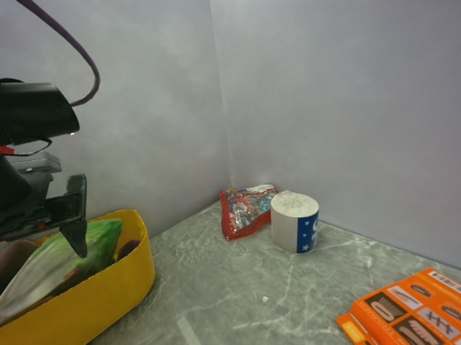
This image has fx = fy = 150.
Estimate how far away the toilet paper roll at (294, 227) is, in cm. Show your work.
Real size ≈ 14.1 cm
Endpoints: (294, 192), (294, 252)
Size in pixels = 252 − 192 = 60 px
Depth = focal length × real size ÷ size in pixels = 150 × 14.1 ÷ 60 = 35.2 cm
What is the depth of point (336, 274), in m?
0.295
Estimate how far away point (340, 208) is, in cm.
40.4
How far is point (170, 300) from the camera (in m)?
0.286
